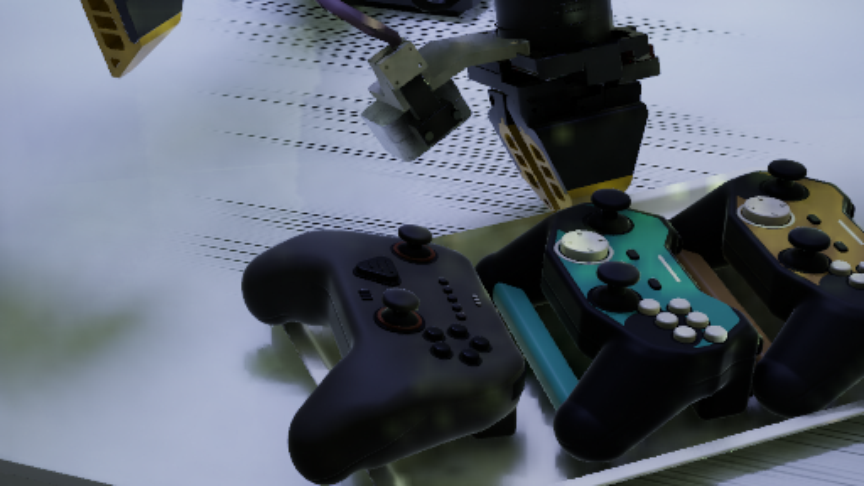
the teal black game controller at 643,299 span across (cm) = 8
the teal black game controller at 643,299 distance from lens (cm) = 71
